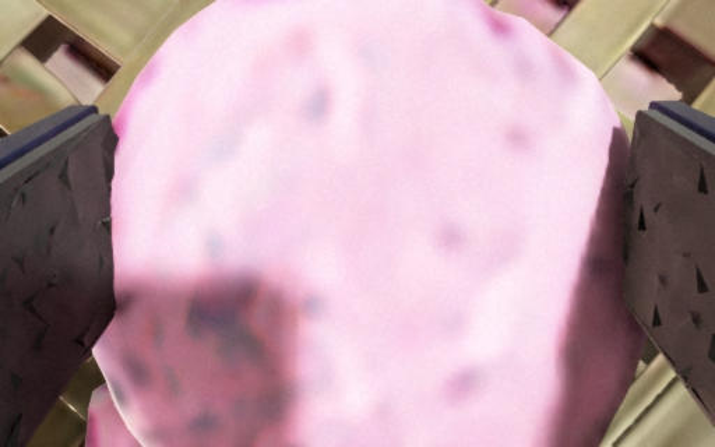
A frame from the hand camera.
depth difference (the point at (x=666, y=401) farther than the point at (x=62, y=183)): 71 mm
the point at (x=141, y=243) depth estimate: 84 mm
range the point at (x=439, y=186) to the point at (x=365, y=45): 21 mm
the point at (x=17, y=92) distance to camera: 144 mm
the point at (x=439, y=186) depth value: 85 mm
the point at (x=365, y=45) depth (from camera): 85 mm
